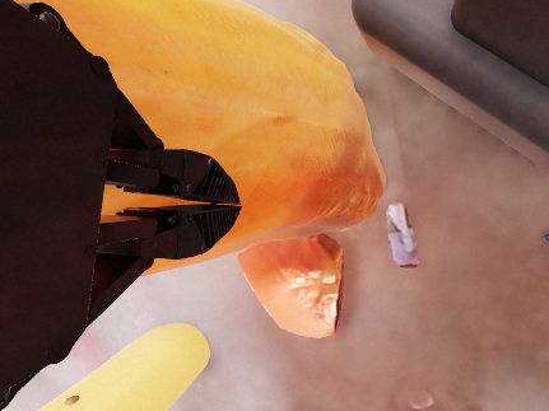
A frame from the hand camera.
Please report the distance between the lens and the point at (308, 183). (in cm) 31.1
For this image, determine the depth of the point at (246, 51). (in cm) 22.1
Say the depth of the point at (362, 159). (in cm) 44.9
is the point at (191, 125) behind the point at (412, 51) depth-wise
Return a boolean. False
Between the point at (246, 51) and the point at (162, 108), how far is it (cm)? 10.6
